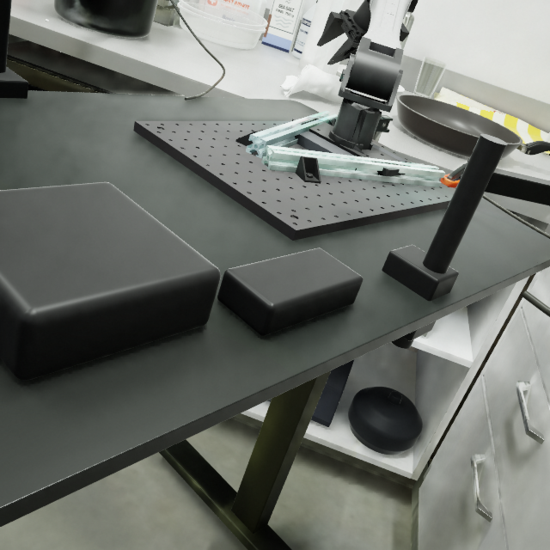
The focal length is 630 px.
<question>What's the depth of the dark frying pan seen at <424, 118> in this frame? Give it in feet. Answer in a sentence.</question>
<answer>Its depth is about 4.6 feet.</answer>
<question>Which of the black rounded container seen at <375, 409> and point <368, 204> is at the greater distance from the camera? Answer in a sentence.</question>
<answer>It's the black rounded container seen at <375, 409>.</answer>
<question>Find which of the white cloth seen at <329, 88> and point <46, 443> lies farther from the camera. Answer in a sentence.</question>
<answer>It would be the white cloth seen at <329, 88>.</answer>
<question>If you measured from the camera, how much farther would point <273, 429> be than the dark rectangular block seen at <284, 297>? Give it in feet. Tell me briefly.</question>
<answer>By about 2.6 feet.</answer>
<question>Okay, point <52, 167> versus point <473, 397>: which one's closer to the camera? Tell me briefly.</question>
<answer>Closer: point <52, 167></answer>
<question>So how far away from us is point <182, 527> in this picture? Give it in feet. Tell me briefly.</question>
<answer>Close to 4.9 feet.</answer>
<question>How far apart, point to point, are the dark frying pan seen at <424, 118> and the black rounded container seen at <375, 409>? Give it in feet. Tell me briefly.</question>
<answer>roughly 2.5 feet</answer>
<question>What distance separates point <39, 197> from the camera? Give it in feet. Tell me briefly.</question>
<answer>1.6 feet, roughly.</answer>
